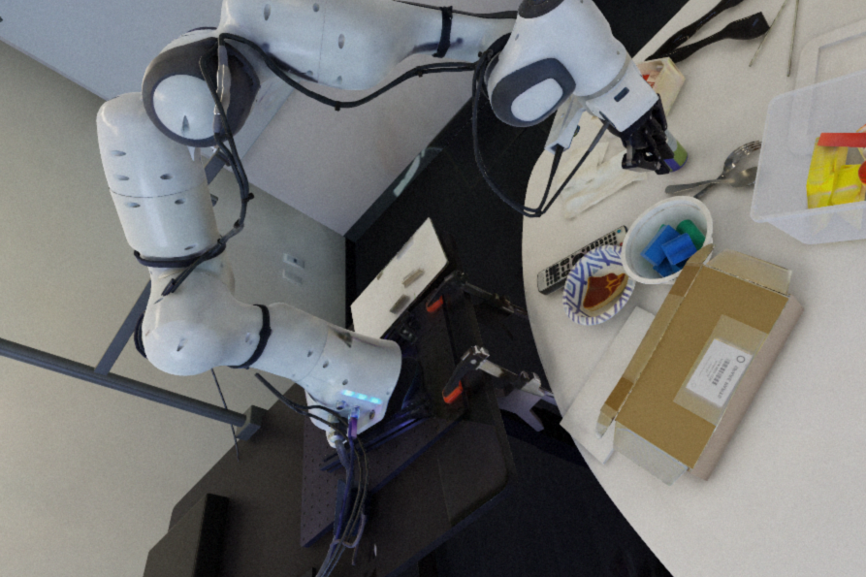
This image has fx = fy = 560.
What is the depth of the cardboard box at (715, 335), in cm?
74.0
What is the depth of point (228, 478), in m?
1.427
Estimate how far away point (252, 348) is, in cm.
82.3
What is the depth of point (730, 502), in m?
0.690
